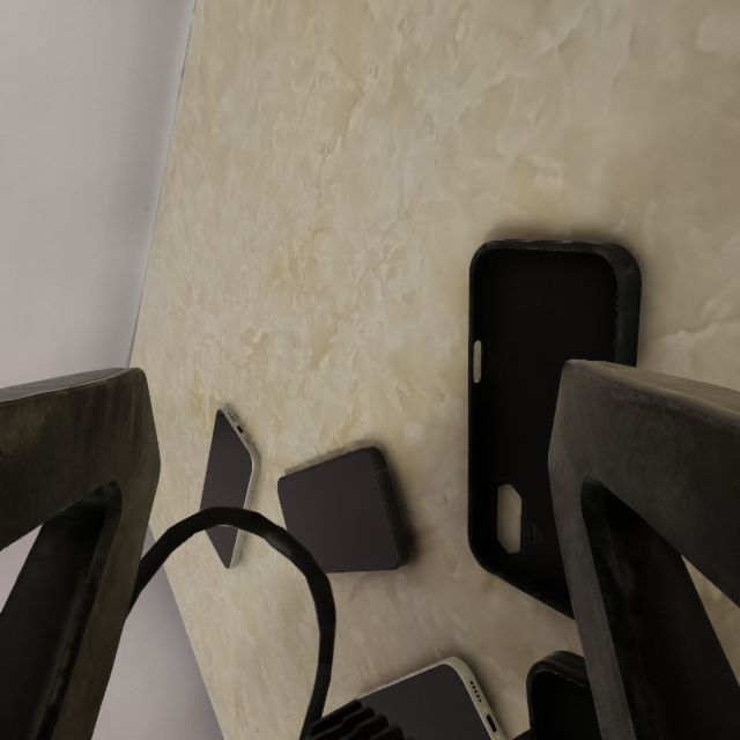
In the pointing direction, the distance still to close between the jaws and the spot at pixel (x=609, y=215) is 17.6 centimeters.
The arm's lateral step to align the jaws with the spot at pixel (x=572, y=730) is 7.3 centimeters right.
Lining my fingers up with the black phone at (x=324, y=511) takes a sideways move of 2.8 centimeters left.
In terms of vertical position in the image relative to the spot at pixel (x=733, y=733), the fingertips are further up.
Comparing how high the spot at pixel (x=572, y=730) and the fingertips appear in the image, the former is lower.
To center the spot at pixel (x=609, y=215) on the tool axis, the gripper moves 8.9 centimeters right and 2.4 centimeters down.
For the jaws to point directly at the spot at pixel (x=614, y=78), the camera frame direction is up.
